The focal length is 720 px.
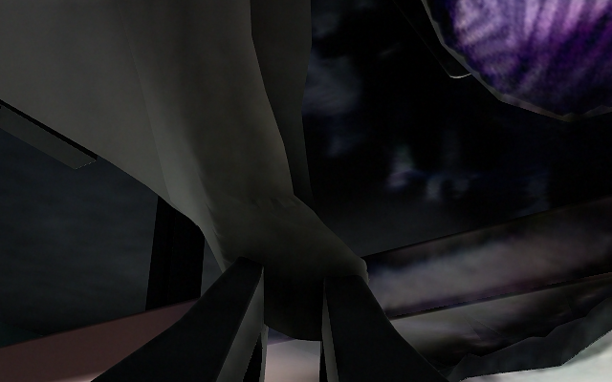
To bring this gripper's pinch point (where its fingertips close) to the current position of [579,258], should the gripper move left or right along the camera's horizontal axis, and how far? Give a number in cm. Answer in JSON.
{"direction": "right", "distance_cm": 10.1}

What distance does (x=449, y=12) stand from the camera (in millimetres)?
448

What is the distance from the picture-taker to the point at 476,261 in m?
0.282

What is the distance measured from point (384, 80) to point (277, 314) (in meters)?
1.286

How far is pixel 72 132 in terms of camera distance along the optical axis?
0.498 ft

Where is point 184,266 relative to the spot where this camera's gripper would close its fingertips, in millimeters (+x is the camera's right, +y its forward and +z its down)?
(-149, 763, 80)

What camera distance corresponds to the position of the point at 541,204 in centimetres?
180.2

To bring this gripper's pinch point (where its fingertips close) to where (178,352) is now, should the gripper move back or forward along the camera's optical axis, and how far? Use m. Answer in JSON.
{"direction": "back", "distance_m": 0.045}

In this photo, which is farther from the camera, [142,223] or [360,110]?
[142,223]

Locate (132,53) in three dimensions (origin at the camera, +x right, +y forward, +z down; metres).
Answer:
(-0.029, 0.120, -0.023)

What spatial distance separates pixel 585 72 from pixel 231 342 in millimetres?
402

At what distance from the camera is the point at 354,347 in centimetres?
7.8

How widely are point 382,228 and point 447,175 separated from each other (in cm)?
30.8

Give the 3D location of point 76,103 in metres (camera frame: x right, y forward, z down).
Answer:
(-0.046, 0.143, -0.017)

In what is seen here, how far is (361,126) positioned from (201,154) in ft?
4.614

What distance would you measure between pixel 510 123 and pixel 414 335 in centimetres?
125.3

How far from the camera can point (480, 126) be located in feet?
4.916

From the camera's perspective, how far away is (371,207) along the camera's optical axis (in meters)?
1.814

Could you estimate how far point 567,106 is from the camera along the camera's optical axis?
1.560 feet

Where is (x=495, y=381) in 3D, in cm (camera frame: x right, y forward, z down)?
(7.5, 28.2, 7.5)

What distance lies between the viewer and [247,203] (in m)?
0.101

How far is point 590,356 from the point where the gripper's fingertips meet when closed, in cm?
16.3

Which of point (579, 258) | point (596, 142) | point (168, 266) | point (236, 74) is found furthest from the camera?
point (596, 142)

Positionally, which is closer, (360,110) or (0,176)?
(360,110)

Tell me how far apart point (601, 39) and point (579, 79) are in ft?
0.126

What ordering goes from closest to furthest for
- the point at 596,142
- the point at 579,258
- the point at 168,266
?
1. the point at 579,258
2. the point at 168,266
3. the point at 596,142

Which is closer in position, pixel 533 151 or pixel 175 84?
pixel 175 84
